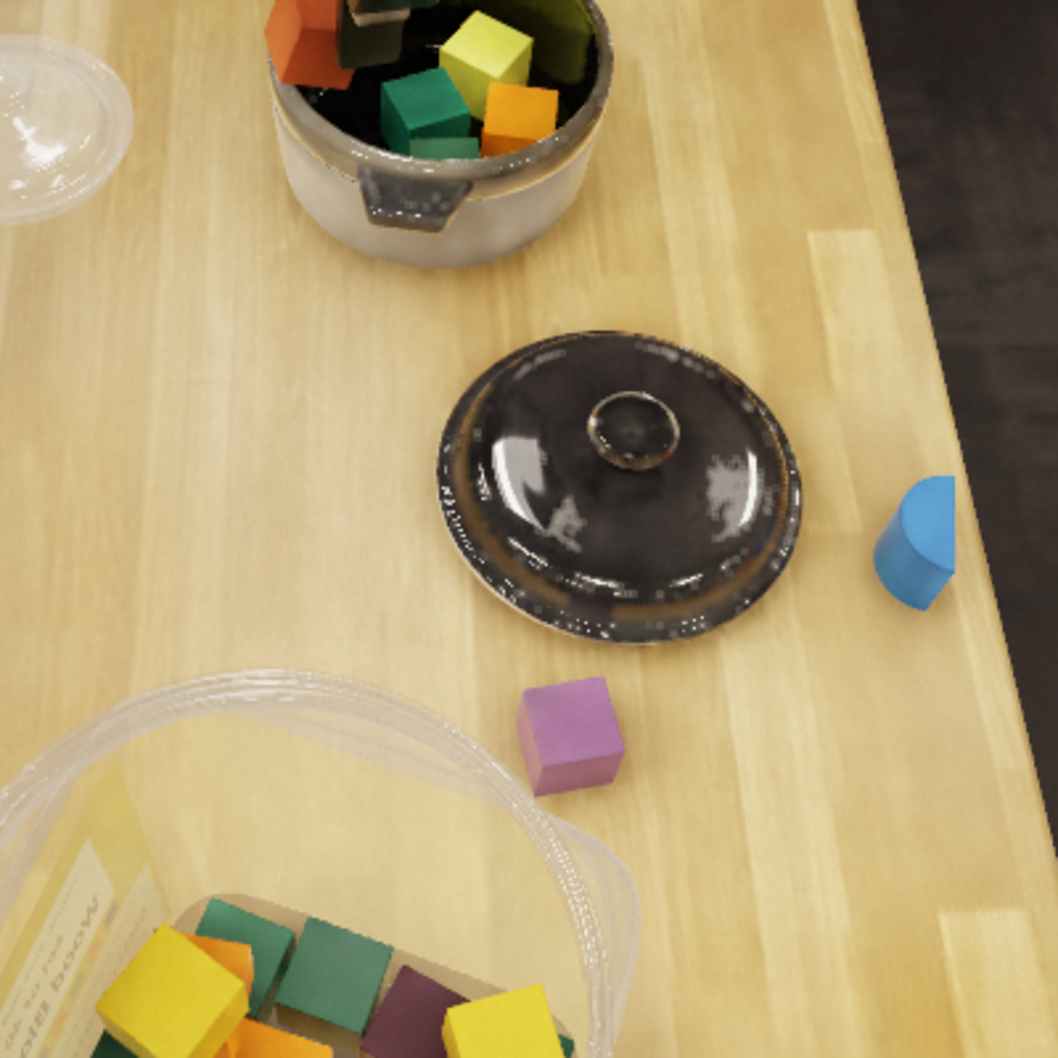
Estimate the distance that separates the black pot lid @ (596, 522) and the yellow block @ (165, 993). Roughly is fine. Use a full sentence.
Taking depth into account, the black pot lid @ (596, 522) and the yellow block @ (165, 993) are 8in apart.

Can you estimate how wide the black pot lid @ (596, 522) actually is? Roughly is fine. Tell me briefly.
The black pot lid @ (596, 522) has a width of 5in.

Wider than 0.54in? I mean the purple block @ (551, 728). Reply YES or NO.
YES

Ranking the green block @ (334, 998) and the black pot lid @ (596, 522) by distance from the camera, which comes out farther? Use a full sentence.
For the green block @ (334, 998) versus the black pot lid @ (596, 522), the deeper object is the black pot lid.

